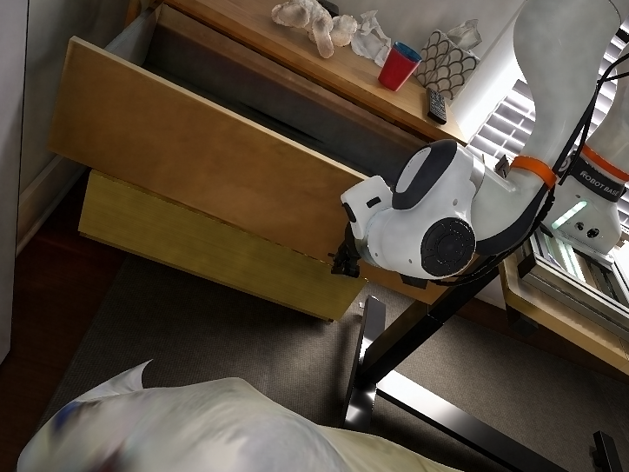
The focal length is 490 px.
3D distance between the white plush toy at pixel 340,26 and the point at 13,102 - 27.0 inches
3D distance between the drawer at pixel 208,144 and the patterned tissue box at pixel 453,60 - 31.6 inches
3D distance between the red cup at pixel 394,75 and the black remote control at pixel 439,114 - 5.5 inches
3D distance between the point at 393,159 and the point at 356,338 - 24.5 inches
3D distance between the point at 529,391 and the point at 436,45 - 51.9 inches
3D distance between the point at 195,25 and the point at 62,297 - 28.7 inches
